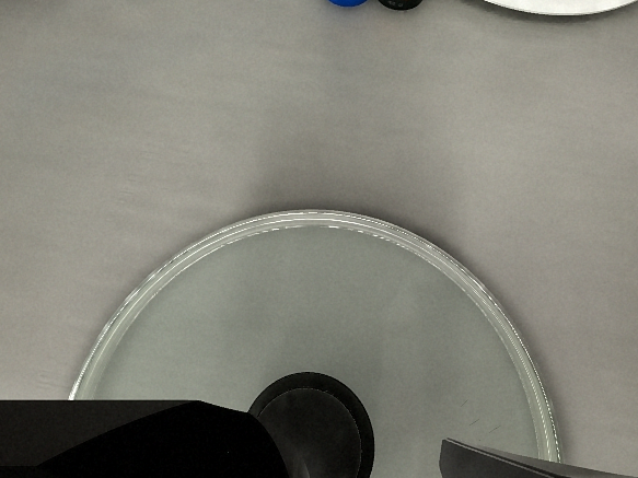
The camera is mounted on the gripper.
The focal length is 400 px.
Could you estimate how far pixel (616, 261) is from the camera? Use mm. 237 millimetres.
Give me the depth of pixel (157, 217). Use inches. 9.9 inches.
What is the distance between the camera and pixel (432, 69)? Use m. 0.293 metres.
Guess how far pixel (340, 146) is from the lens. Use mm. 270 millimetres.
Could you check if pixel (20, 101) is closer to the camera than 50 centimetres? Yes.
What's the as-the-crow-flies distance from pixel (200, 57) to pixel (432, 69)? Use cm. 17.4 centimetres.
